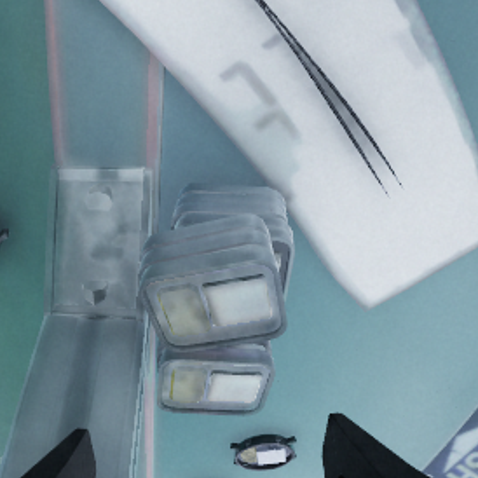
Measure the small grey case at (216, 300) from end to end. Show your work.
True span ≈ 4.4 cm
Endpoints: (146, 312), (282, 289)
Apparent span = sqrt((282 - 146)^2 + (312 - 289)^2) = 138 px
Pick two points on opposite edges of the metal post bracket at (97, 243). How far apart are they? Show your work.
True span ≈ 6.1 cm
Endpoints: (95, 320), (101, 165)
Apparent span = sqrt((101 - 95)^2 + (320 - 165)^2) = 155 px
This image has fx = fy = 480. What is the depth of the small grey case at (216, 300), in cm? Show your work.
Distance = focal length * true span / apparent span = 480 * 4.4 / 138 = 15.3 cm
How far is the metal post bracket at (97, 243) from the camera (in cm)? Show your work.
Distance = focal length * true span / apparent span = 480 * 6.1 / 155 = 18.9 cm
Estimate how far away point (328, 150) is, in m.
0.179
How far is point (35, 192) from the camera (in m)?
0.199
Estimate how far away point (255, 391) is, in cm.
18.5
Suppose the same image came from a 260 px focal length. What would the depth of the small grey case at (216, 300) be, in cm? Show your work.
Distance = focal length * true span / apparent span = 260 * 4.4 / 138 = 8.3 cm
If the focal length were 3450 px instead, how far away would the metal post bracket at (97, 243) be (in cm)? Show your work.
Distance = focal length * true span / apparent span = 3450 * 6.1 / 155 = 135.8 cm
